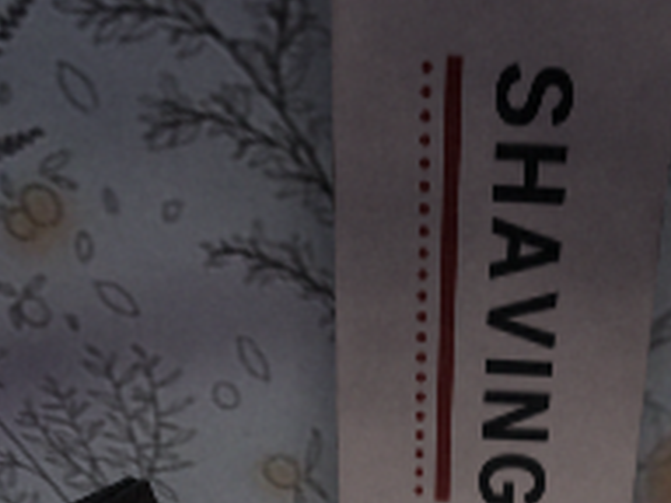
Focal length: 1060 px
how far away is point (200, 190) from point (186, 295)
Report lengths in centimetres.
2.4
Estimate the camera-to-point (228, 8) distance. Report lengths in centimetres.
21.2
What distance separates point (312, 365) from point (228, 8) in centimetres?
7.6
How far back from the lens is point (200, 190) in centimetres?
22.5
